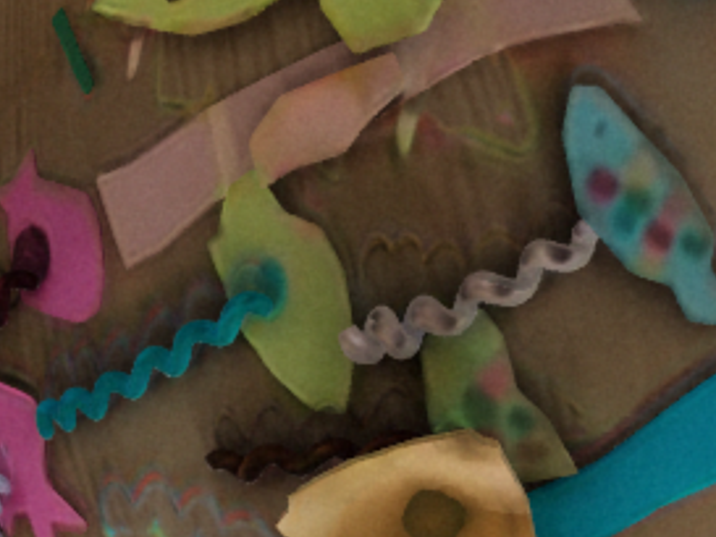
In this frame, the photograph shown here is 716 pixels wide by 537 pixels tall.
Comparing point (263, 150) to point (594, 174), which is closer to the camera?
point (594, 174)

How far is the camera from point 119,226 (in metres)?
0.19

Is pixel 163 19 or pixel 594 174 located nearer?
pixel 594 174

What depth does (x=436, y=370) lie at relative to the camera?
0.529 feet

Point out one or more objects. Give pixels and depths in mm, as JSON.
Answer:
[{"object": "light blue fish", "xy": [604, 184], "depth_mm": 155}]

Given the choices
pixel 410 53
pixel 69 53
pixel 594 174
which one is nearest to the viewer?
pixel 594 174

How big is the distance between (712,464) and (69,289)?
19.4 centimetres

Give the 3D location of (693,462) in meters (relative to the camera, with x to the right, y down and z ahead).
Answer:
(0.088, 0.050, 0.145)

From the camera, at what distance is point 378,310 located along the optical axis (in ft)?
0.51

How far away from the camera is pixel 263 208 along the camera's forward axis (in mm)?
176

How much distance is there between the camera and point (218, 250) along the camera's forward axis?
17.7cm

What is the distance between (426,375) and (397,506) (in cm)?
3.5

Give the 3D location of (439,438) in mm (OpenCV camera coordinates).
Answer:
(16, 33, 122)

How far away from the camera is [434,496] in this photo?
0.16 metres

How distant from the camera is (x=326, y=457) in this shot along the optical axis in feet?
0.52

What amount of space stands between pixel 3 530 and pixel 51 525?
23mm

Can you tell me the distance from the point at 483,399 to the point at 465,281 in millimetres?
30

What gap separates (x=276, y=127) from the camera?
176 mm
